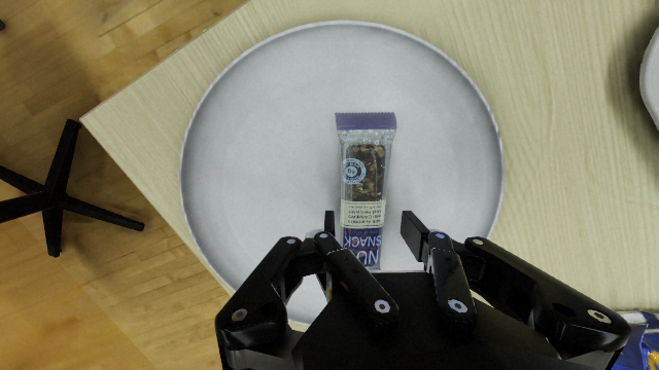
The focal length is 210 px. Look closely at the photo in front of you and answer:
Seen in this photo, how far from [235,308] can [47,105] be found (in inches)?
55.44

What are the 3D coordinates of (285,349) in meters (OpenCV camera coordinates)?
(-0.014, 0.055, 0.069)

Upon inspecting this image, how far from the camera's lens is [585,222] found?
0.196 m

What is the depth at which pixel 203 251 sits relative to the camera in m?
0.186

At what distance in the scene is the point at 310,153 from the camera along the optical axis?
0.567 ft

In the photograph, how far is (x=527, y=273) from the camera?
0.297 ft

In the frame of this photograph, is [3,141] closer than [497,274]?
No

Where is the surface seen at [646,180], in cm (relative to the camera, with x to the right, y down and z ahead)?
(27.9, -0.4, 18.4)

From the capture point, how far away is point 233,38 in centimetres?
15.4

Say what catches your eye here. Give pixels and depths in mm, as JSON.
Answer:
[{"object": "nut bar", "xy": [359, 173], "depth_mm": 160}]

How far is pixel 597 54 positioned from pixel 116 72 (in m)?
1.266

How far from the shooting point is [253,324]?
2.68 inches

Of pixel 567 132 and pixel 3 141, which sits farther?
pixel 3 141

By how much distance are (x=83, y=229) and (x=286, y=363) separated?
1524mm

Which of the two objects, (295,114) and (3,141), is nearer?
(295,114)

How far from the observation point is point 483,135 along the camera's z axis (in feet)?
0.533

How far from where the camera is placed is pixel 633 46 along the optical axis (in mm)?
154

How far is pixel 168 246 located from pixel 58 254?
21.45 inches
